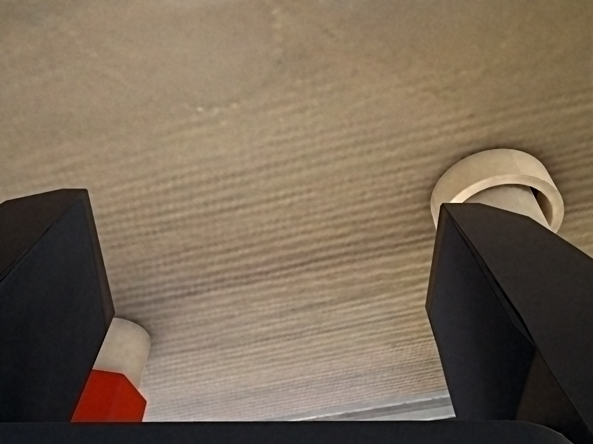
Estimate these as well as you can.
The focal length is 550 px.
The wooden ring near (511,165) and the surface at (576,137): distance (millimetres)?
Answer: 26 millimetres
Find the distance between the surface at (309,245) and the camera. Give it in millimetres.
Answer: 220 millimetres
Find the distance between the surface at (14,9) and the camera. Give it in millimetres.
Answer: 159 millimetres
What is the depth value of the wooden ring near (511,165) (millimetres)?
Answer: 180 millimetres
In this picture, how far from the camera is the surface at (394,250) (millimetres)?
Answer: 221 millimetres
